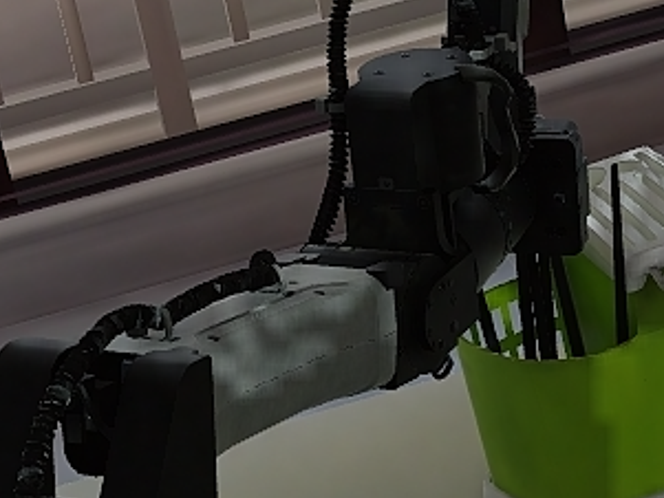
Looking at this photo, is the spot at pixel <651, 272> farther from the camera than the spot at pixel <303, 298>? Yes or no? Yes
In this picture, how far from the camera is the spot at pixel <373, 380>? 1.27 meters
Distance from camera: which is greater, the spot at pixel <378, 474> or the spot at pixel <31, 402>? The spot at pixel <378, 474>
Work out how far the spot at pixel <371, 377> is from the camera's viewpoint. 1.26 meters
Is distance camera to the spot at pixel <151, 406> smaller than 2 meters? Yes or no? Yes
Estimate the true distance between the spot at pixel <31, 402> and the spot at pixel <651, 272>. 0.56 meters
